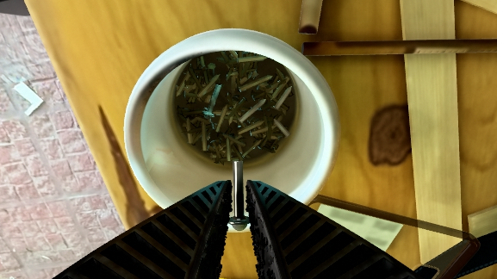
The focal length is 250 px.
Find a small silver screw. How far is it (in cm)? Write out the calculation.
Location: (237, 166)
Edge pixels: (239, 161), (239, 230)
Apparent size = 230 - 161 = 69 px
Physical size ≈ 2.2 cm
Depth = focal length · physical size / apparent size = 250 · 2.2 / 69 = 8.0 cm
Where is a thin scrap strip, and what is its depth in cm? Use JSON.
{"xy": [442, 175], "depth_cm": 20.5}
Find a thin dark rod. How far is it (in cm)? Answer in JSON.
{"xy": [330, 47], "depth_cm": 15.9}
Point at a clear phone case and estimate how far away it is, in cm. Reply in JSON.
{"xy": [448, 241], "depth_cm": 23.0}
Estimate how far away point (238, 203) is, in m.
0.081
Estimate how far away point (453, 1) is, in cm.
15.6
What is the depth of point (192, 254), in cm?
4.8
